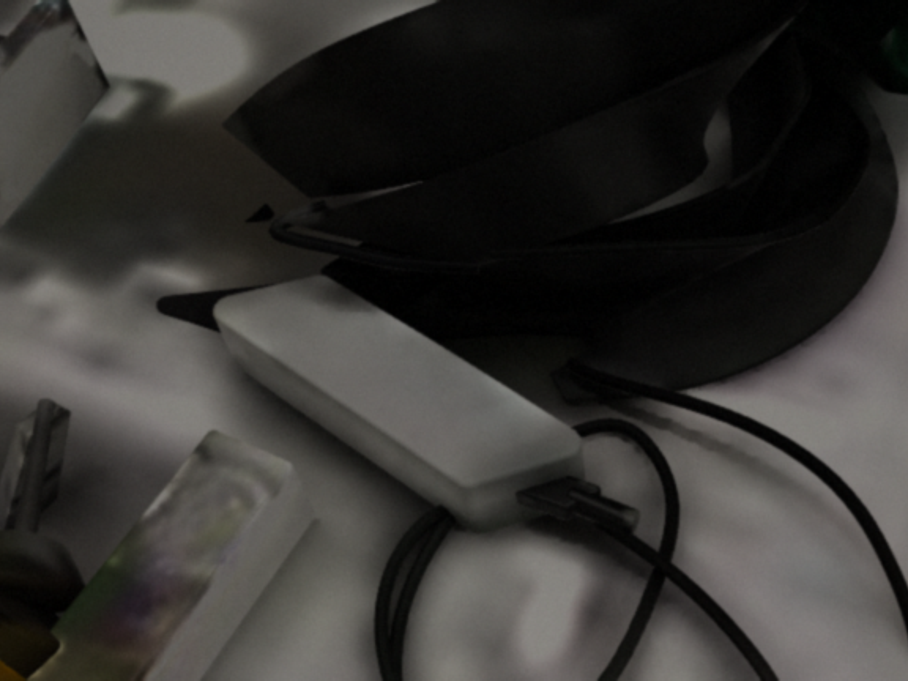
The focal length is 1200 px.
<question>How wide must the gripper open to fit around the charger near (465,412)? [centimetres]</question>
<answer>4.0</answer>
